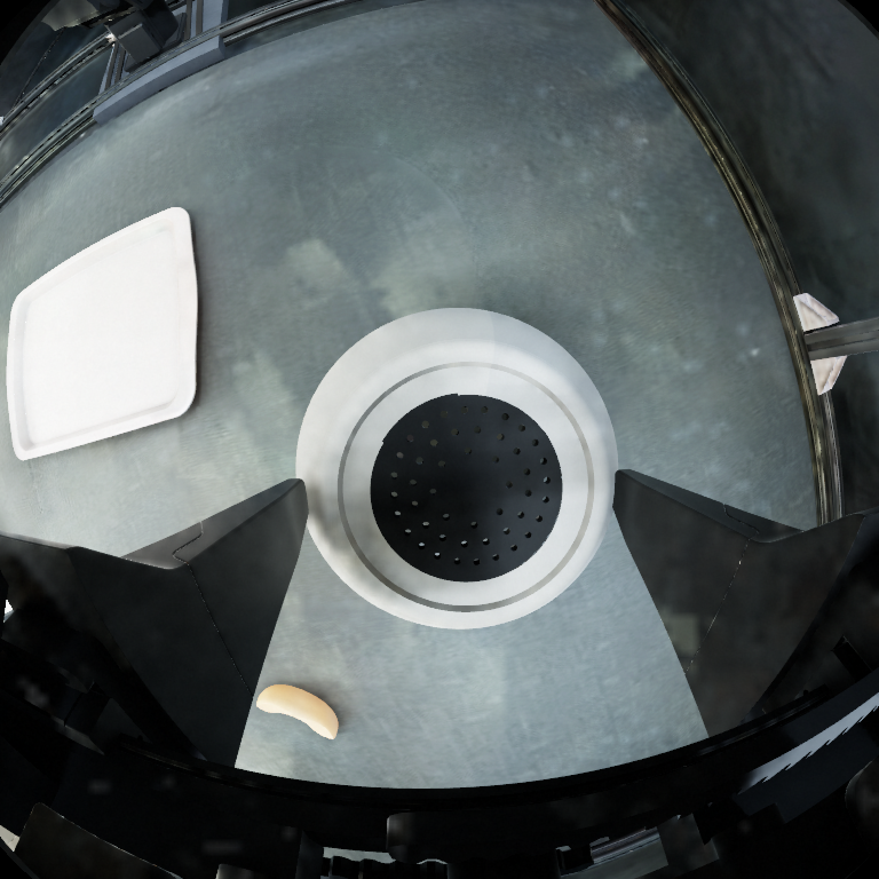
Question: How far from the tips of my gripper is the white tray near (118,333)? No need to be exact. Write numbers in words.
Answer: Eleven inches

